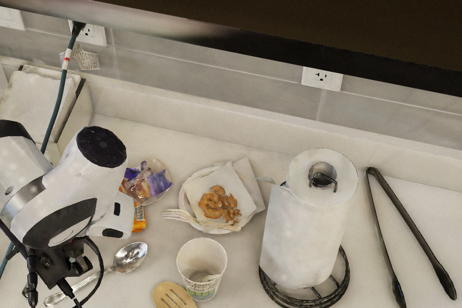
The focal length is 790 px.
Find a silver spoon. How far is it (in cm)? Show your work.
Location: (139, 245)
Opposite edges: (115, 271), (144, 242)
Span in the image = √((144 - 115)² + (271 - 242)²) = 41 px
True span ≈ 7.5 cm
Distance from the camera = focal length × true span / span in the image = 790 × 7.5 / 41 = 144.5 cm
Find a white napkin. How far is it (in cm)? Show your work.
Location: (232, 182)
Opposite edges: (191, 206), (256, 180)
Span in the image = √((256 - 191)² + (206 - 180)²) = 70 px
True span ≈ 13.8 cm
Distance from the camera = focal length × true span / span in the image = 790 × 13.8 / 70 = 155.7 cm
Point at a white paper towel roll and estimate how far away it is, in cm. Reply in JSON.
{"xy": [315, 243], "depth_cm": 126.9}
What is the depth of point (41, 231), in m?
0.991
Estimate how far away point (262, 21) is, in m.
0.902
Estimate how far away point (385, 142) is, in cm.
148.6
